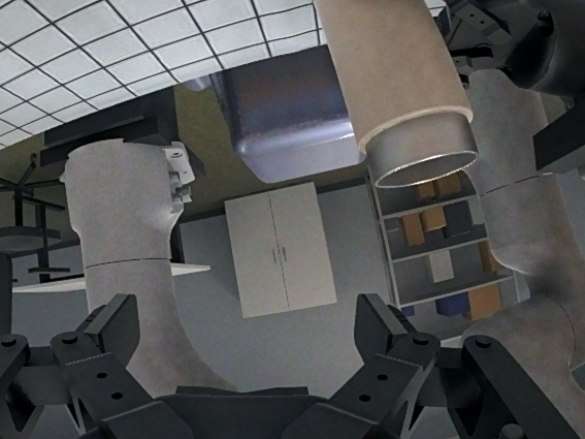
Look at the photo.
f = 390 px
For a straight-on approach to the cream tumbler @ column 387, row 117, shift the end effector six centimetres to the right and eight centimetres up.
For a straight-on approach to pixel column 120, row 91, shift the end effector thirteen centimetres to the left and twelve centimetres up.
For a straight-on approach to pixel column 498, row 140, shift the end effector twenty-eight centimetres to the right and eight centimetres up.
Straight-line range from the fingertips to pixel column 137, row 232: thirty-one centimetres.
